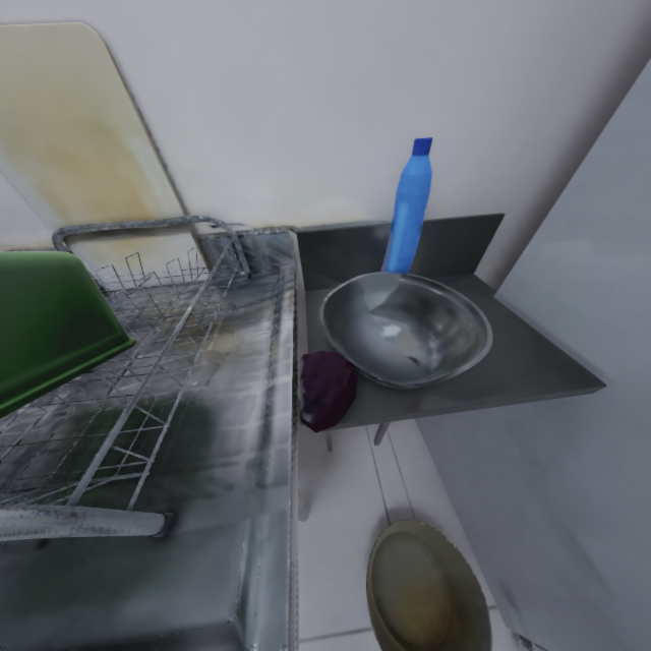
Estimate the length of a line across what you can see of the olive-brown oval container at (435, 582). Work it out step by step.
Actual span ≈ 33.5 cm
Edges: (366, 584), (479, 584)
Span in pixels = 479 − 366 = 113 px
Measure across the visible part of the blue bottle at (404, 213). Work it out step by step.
Actual span ≈ 6.0 cm
Edges: (392, 211), (423, 217)
Span in pixels = √((423 − 392)² + (217 − 211)²) = 32 px
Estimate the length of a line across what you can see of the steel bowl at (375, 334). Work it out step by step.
Actual span ≈ 27.2 cm
Edges: (323, 330), (491, 330)
Span in pixels = 491 − 323 = 168 px
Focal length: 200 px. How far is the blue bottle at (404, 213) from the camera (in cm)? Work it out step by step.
Depth = focal length × actual span / span in pixels = 200 × 6.0 / 32 = 37.5 cm
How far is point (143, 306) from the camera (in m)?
0.43
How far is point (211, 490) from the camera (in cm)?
19.6
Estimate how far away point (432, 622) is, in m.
0.63
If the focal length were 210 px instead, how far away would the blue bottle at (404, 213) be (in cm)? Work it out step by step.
Depth = focal length × actual span / span in pixels = 210 × 6.0 / 32 = 39.4 cm
